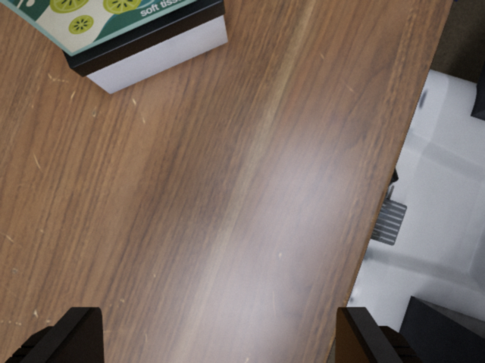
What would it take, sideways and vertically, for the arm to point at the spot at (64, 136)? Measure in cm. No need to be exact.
Left by 15 cm / up by 4 cm.
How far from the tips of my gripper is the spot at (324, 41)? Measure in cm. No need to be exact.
32 cm.
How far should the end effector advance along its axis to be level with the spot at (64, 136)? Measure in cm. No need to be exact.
28 cm.
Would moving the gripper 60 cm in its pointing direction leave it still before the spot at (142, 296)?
No.
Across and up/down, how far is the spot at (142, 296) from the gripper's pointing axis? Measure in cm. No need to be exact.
Left by 8 cm / down by 9 cm.
